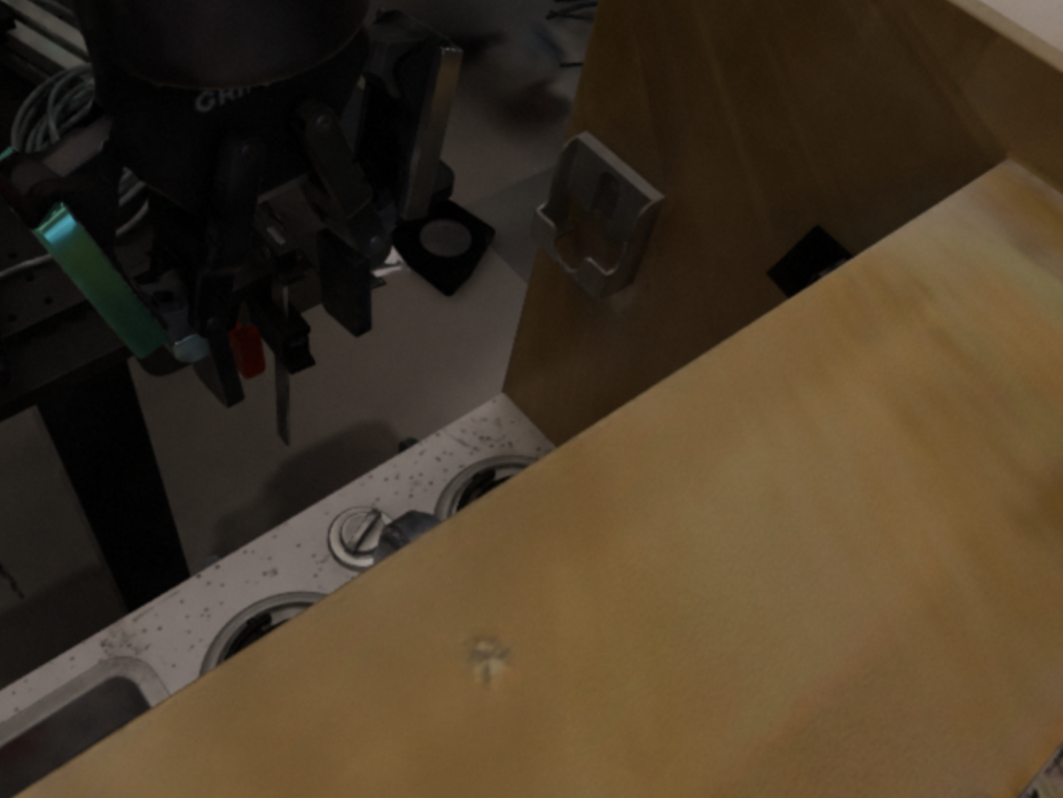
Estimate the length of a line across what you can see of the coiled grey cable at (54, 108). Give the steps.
Physical size ≈ 3.7 cm
Opposite edges: (36, 88), (70, 126)
Size in pixels = √((70 - 36)² + (126 - 88)²) = 51 px
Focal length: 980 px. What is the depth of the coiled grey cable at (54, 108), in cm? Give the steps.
Depth = focal length · physical size / size in pixels = 980 · 3.7 / 51 = 71.1 cm
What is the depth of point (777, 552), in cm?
28.1
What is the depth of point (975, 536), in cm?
29.1
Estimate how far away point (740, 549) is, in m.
0.280
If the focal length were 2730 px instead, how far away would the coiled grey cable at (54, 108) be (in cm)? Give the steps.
Depth = focal length · physical size / size in pixels = 2730 · 3.7 / 51 = 198.1 cm
